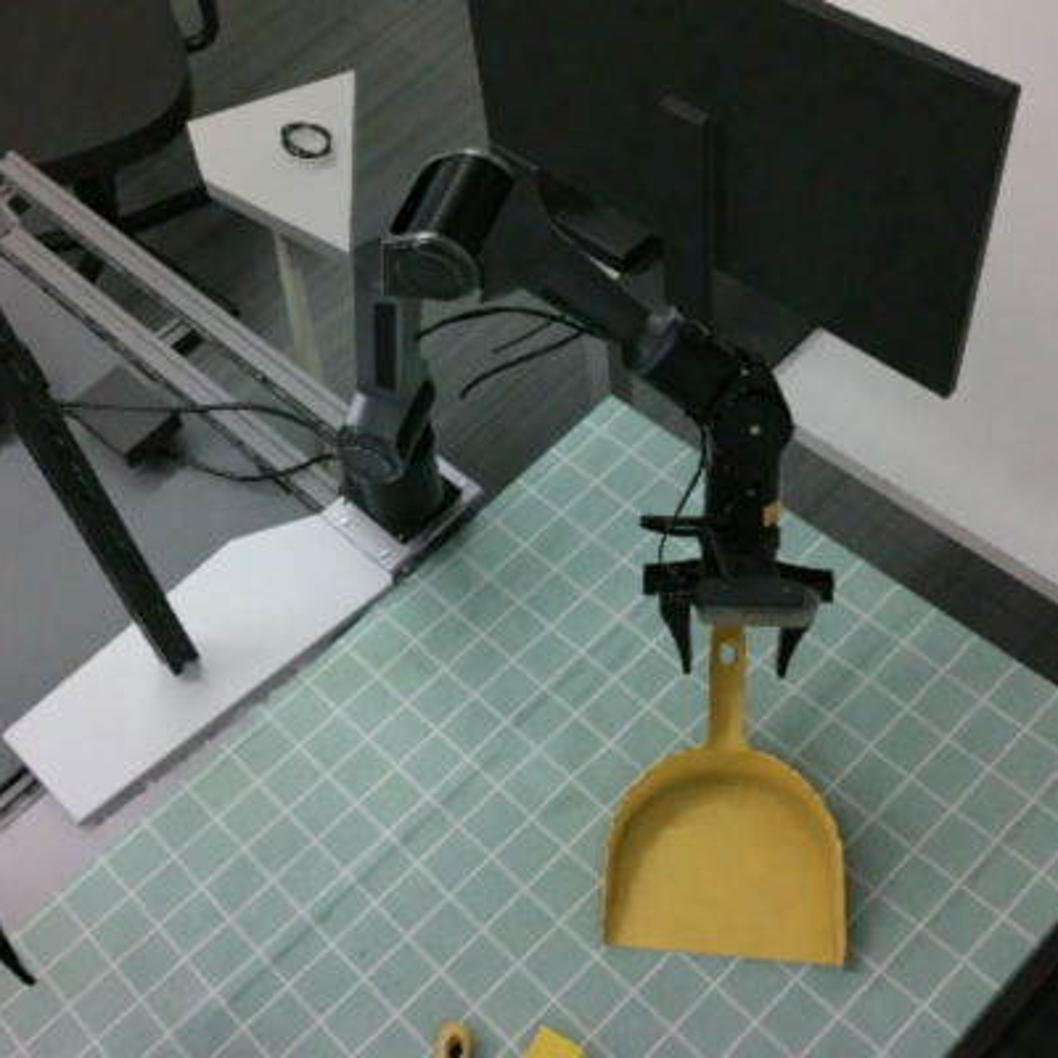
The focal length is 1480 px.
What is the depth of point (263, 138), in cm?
189.4
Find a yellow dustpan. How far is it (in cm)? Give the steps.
Pixel: (749, 892)
Edge pixels: (721, 954), (745, 663)
Apparent span = √((745 − 721)² + (954 − 663)²) = 292 px
Actual span ≈ 22.9 cm
Depth = focal length × actual span / apparent span = 1480 × 22.9 / 292 = 116.1 cm
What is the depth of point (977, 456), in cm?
134.4
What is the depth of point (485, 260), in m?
1.00
